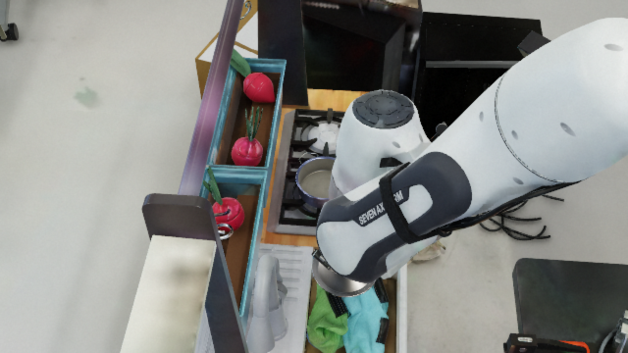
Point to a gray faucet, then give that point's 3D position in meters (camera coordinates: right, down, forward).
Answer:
(257, 340), at (-0.074, 0.217, 0.980)

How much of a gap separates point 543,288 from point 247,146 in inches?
19.52

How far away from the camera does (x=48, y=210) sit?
204.9 cm

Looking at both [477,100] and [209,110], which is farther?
[209,110]

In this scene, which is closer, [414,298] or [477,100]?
[477,100]

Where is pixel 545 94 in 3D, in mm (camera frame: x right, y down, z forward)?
(168, -60, 541)

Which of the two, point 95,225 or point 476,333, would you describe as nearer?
point 476,333

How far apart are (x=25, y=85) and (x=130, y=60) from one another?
34.3cm

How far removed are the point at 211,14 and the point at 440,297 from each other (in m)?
1.353

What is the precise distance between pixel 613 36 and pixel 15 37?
236.1cm

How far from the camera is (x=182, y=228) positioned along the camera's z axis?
0.693 metres

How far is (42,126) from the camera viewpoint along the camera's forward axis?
2.263m

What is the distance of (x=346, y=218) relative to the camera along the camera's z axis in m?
0.755

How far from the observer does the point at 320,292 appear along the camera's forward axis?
3.996 feet

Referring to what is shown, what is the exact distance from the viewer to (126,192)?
209.0 centimetres

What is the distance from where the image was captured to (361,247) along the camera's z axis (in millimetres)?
754

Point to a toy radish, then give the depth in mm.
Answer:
[263, 89], 1294 mm

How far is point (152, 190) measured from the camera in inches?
82.48

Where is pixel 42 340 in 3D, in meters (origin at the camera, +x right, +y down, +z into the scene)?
(-0.651, 0.395, 1.786)
